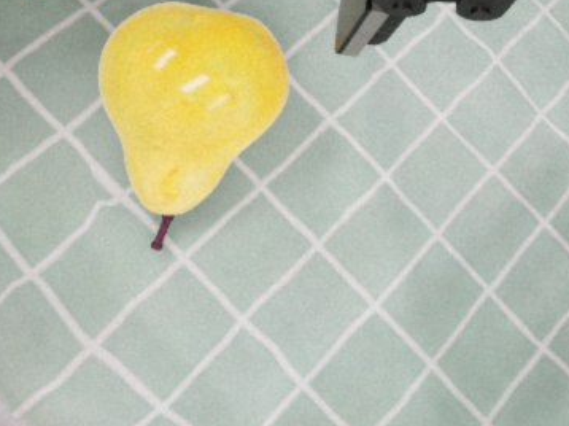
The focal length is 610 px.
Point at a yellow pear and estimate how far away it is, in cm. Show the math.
Position in the image: (172, 107)
Opposite edges: (105, 45), (233, 158)
Apparent size = √((233 − 105)² + (158 − 45)²) = 171 px
Physical size ≈ 6.7 cm
Depth = focal length × physical size / apparent size = 610 × 6.7 / 171 = 23.9 cm
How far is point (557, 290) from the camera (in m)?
0.32
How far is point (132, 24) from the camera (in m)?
0.24
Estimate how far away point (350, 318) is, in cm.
29.1
